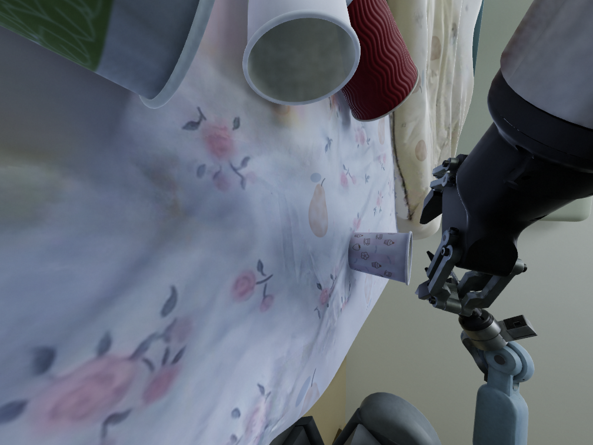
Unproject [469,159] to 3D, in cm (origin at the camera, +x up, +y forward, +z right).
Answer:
(3.6, 11.3, 9.7)

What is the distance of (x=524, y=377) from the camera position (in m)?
0.450

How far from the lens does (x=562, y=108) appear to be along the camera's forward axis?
60mm

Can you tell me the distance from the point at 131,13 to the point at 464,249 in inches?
6.77

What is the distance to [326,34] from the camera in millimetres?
144

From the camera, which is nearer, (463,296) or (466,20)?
(463,296)

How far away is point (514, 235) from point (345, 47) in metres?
0.153

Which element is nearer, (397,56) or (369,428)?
(397,56)

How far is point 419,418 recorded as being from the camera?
0.346 meters

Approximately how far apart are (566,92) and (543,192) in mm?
46

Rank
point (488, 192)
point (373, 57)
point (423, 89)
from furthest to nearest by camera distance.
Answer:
point (423, 89), point (373, 57), point (488, 192)

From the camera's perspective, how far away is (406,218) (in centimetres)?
55.2

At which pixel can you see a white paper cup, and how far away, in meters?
(317,38), 0.149 meters

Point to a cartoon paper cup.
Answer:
(396,254)

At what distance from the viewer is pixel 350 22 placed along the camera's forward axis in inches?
7.18

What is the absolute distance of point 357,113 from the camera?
271 mm

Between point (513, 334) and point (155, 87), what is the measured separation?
2.387 ft

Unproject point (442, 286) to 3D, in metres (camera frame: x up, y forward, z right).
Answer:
(-0.045, 0.142, 0.103)

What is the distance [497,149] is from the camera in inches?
3.64
